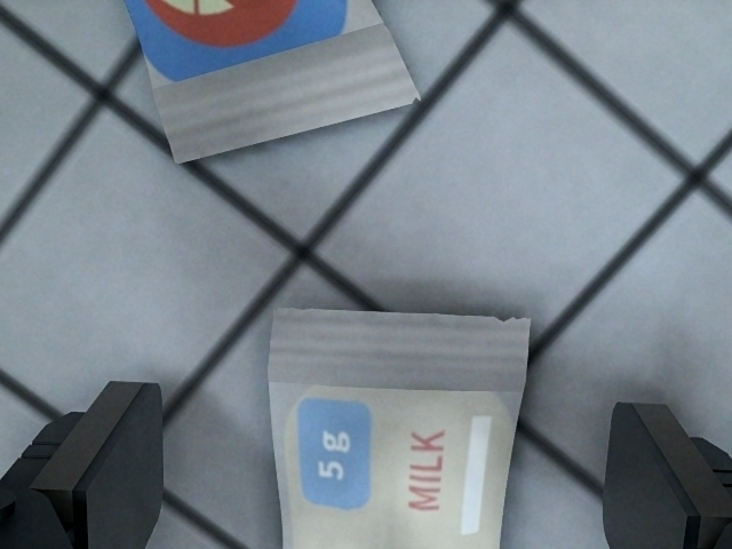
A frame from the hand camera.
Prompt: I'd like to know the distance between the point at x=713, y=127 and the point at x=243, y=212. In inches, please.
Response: ~2.8 in

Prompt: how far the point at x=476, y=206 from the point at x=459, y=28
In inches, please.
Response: ~1.0 in

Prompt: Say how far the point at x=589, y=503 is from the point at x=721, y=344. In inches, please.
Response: ~1.3 in

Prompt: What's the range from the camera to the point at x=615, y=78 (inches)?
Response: ~5.8 in

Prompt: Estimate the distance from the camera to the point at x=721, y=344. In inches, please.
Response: ~6.2 in

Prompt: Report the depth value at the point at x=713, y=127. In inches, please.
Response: ~5.9 in

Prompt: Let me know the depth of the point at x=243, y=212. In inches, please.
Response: ~6.1 in

